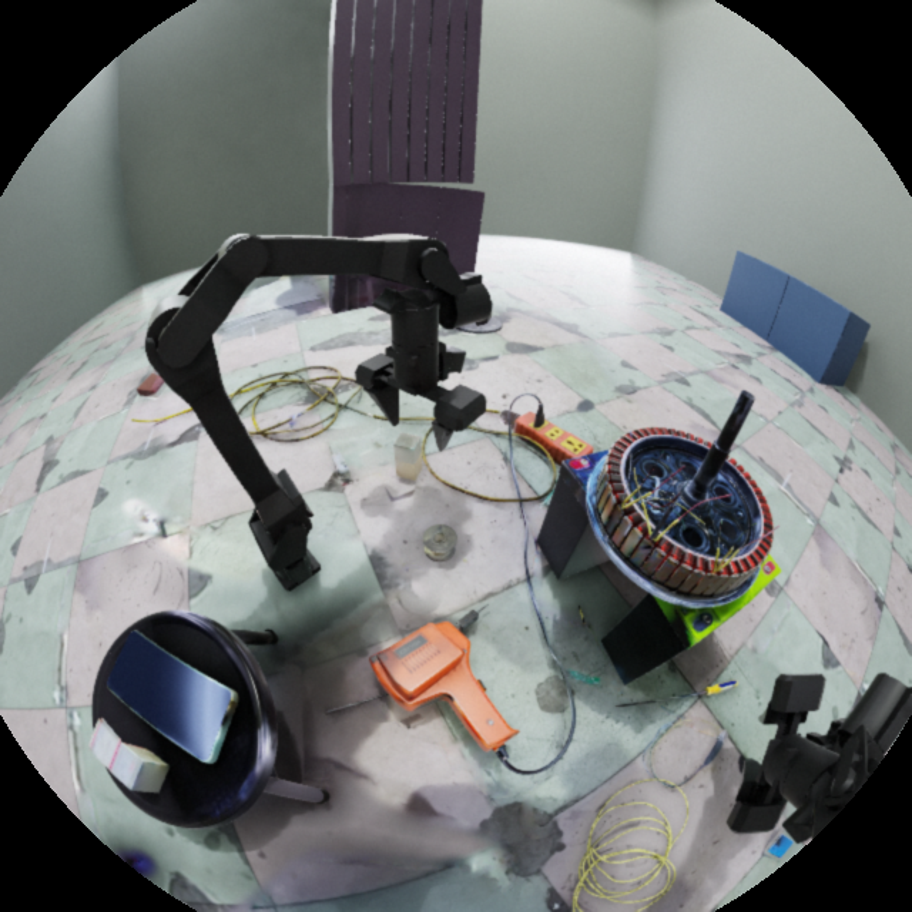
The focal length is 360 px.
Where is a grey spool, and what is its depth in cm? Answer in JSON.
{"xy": [445, 546], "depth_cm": 49.7}
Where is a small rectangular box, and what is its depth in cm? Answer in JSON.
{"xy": [409, 463], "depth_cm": 60.2}
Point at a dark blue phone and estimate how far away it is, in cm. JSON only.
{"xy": [160, 679], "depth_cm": 22.2}
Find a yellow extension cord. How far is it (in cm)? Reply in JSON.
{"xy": [281, 379], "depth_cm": 84.9}
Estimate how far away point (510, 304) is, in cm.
135.5
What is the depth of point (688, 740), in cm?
29.3
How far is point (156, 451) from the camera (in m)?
0.655
